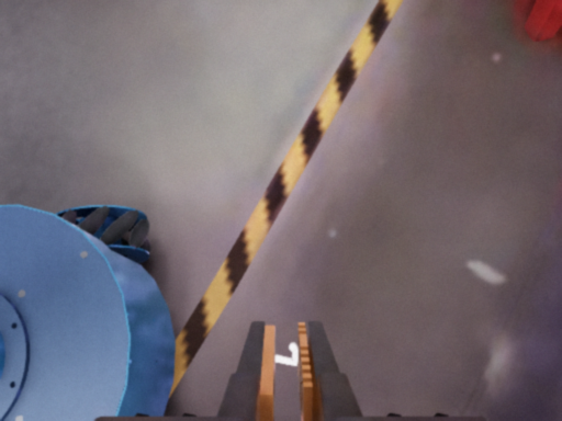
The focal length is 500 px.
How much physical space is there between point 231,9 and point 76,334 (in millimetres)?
856

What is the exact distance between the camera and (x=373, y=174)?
3.507ft

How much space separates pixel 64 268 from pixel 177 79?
575 mm

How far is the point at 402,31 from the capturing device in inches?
45.80

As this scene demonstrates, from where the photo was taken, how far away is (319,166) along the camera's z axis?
1.089 meters

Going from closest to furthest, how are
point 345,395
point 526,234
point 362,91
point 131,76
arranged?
point 345,395 < point 526,234 < point 362,91 < point 131,76

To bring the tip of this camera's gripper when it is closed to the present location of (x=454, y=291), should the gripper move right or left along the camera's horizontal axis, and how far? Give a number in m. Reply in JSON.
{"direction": "right", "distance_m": 0.339}

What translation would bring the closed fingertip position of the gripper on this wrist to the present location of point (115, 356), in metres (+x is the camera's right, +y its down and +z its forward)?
(-0.249, 0.179, 0.599)

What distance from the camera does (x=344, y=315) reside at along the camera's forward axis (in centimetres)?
99.1

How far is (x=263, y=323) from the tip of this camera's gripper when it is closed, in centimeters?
1.0

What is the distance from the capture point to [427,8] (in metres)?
1.174

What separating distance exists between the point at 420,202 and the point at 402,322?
9.88 inches

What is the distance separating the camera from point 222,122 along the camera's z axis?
1148 millimetres

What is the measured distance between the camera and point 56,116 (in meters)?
1.205

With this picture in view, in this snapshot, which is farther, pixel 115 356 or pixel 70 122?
pixel 70 122

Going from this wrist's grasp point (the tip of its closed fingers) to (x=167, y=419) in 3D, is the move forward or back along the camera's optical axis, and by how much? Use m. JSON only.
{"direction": "back", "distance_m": 0.068}

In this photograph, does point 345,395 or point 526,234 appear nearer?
point 345,395

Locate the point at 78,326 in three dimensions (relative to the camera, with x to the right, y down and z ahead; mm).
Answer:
(-311, 178, 770)

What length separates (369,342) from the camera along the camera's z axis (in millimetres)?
970

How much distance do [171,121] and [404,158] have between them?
1.757 feet

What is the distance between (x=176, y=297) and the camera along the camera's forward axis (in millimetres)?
1041

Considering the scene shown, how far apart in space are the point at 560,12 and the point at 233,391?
119.9cm

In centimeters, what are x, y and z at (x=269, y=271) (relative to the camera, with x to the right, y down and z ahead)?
(-2.4, 12.6, 103.4)

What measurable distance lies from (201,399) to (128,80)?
75.4cm

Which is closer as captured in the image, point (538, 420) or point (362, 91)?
point (538, 420)

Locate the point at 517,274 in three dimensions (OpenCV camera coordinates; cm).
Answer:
(46.1, 12.5, 97.5)

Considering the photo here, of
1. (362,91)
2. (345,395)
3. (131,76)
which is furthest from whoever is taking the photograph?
(131,76)
